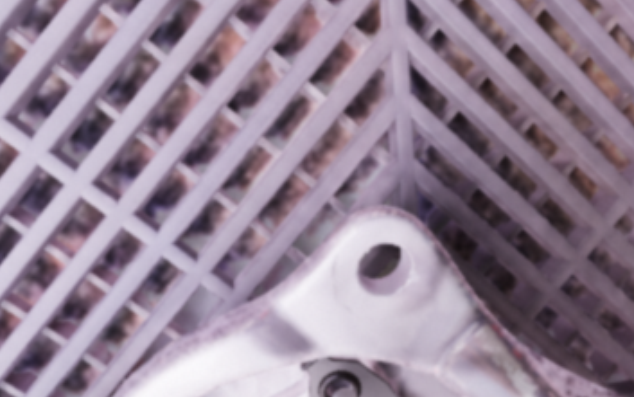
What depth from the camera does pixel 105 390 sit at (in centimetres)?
17.0

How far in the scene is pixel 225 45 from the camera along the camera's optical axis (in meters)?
0.182

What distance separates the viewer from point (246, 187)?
186mm

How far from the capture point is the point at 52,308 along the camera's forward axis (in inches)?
6.55

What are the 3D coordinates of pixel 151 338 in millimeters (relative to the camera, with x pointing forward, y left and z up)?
(170, 47, -40)

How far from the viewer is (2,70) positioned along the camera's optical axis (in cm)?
17.6

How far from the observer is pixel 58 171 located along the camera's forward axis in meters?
0.164

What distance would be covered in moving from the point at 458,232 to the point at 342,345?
84mm

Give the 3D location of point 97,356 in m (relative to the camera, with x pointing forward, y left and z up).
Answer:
(0.176, 0.064, -0.047)

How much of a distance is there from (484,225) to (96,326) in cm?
11.5

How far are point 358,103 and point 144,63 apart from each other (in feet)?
0.207

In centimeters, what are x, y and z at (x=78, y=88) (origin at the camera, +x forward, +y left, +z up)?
(16.2, 6.1, 2.7)

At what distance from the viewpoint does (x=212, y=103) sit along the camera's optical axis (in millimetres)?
166

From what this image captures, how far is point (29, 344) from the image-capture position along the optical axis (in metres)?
0.168

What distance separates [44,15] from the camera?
0.578 ft
